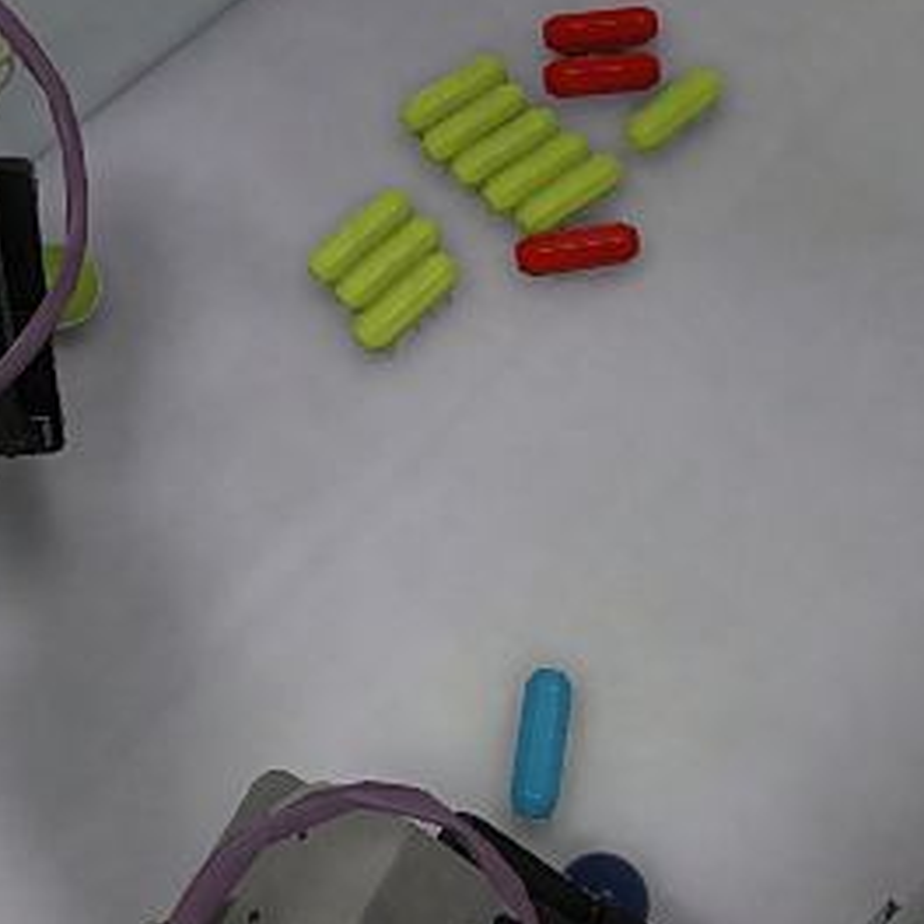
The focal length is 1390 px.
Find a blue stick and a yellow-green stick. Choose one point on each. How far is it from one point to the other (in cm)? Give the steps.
Blue stick: pixel (530, 778), depth ~ 48.5 cm
Yellow-green stick: pixel (351, 239), depth ~ 57.2 cm
Difference across the image ~ 20.9 cm
Depth difference = 57.2 - 48.5 = 8.7 cm
Total distance = sqrt(difference across the image**2 + depth difference**2) = sqrt(20.9**2 + 8.7**2) = 22.6 cm
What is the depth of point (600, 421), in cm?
56.1
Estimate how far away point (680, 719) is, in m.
0.512
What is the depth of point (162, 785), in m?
0.495
